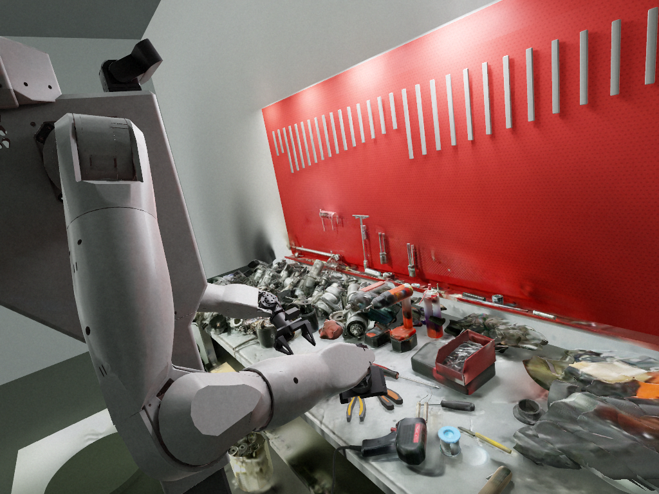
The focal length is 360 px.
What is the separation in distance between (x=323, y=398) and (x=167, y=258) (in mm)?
430

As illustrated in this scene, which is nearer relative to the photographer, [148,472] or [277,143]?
[148,472]

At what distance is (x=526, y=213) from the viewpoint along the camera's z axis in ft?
3.561

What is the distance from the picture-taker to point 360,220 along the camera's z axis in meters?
1.673

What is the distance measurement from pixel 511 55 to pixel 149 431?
1171mm

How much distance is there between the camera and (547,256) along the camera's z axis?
107.1cm

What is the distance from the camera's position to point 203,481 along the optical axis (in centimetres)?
89.8

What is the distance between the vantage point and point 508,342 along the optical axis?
111.0cm

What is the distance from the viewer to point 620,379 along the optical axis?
87.6cm

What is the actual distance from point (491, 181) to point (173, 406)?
1075 millimetres

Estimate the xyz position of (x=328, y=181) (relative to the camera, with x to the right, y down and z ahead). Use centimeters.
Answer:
(-0.5, -32.8, 181.8)

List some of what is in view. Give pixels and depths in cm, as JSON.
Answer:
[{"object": "red parts bin", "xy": [464, 366], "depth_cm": 95.8}, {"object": "red panel", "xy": [594, 163], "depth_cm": 91.4}]

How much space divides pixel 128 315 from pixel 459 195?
3.607 ft

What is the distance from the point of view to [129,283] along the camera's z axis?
1.456 ft

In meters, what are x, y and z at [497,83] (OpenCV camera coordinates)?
(0.485, -0.470, 1.042)

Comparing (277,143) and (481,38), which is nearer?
(481,38)

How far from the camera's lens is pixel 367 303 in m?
1.258

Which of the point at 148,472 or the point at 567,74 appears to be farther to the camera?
the point at 567,74
